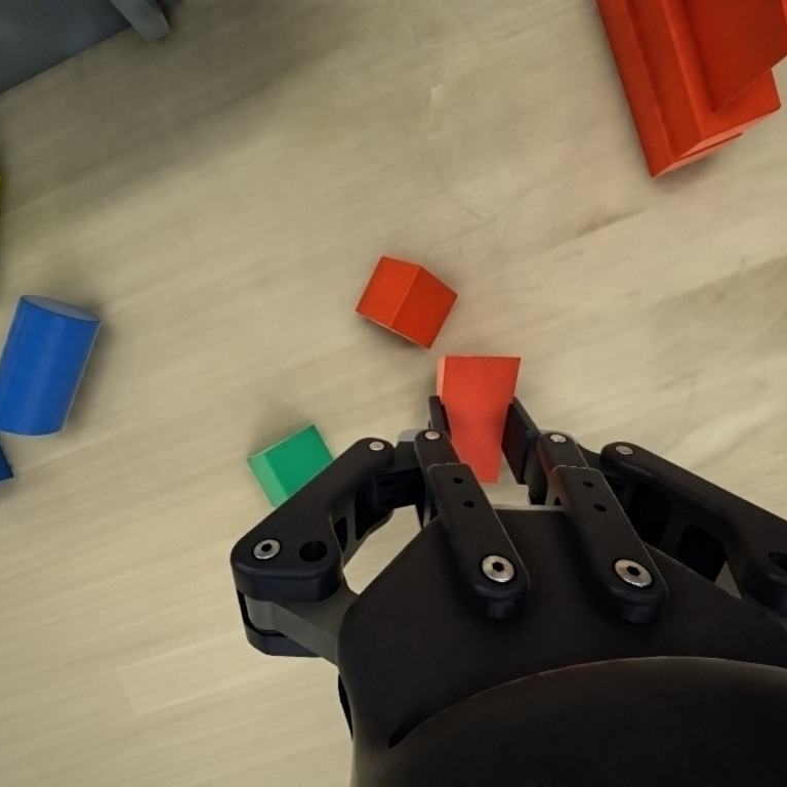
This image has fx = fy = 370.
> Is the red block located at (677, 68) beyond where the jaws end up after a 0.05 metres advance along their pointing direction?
no
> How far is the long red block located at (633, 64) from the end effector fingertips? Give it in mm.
Close to 160 millimetres.
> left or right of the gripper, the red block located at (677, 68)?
Hmm, right.
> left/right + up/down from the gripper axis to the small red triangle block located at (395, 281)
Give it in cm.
The gripper should go 3.5 centimetres left and 5.6 centimetres up.
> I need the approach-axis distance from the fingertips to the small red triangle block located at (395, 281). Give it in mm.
Something like 19 millimetres.
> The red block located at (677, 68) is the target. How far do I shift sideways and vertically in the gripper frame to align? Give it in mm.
Move 70 millimetres right and 132 millimetres up.
